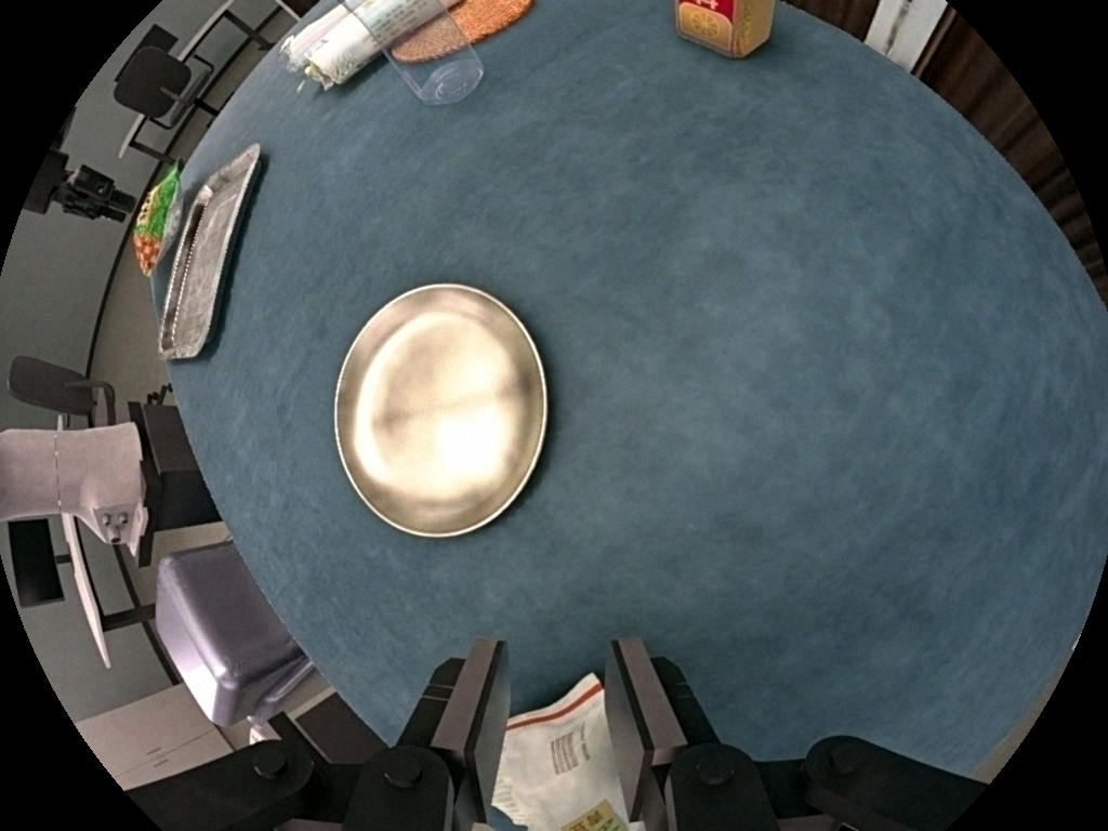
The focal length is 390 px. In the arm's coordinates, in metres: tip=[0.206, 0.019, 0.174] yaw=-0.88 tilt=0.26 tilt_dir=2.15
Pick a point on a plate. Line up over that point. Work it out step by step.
Plate: at (422, 418)
Spot straight below the gripper: (616, 544)
Gap right in the picture ≈ -0.109 m
Gap up in the picture ≈ 0.063 m
Picture right, in the arm's axes = (cos(yaw), sin(yaw)) = (cos(-0.88), sin(-0.88)) = (0.637, -0.771)
Picture up, in the arm's axes = (-sin(yaw), cos(yaw)) = (0.771, 0.637)
Move = gap right × picture right + gap up × picture up = -0.109 × (0.637, -0.771) + 0.063 × (0.771, 0.637) = (-0.021, 0.124) m
Target = tip + move = (0.206, 0.019) + (-0.021, 0.124) = (0.185, 0.143) m
Length of the move = √((-0.021)² + 0.124²) = 0.126 m
Lined up already (within 0.02 m)? 0.126 ≥ 0.02, so no
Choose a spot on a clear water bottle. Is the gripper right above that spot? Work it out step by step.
Clear water bottle: at (417, 41)
Spot straight below the gripper: (616, 544)
Gap right in the picture ≈ -0.104 m
Gap up in the picture ≈ 0.300 m
Picture right, in the arm's axes = (cos(yaw), sin(yaw)) = (cos(-0.88), sin(-0.88)) = (0.637, -0.771)
Picture up, in the arm's axes = (-sin(yaw), cos(yaw)) = (0.771, 0.637)
Move = gap right × picture right + gap up × picture up = -0.104 × (0.637, -0.771) + 0.300 × (0.771, 0.637) = (0.165, 0.271) m
Target = tip + move = (0.206, 0.019) + (0.165, 0.271) = (0.371, 0.290) m
Length of the move = √(0.165² + 0.271²) = 0.317 m
Lined up (within 0.02 m)? 0.317 ≥ 0.02, so no
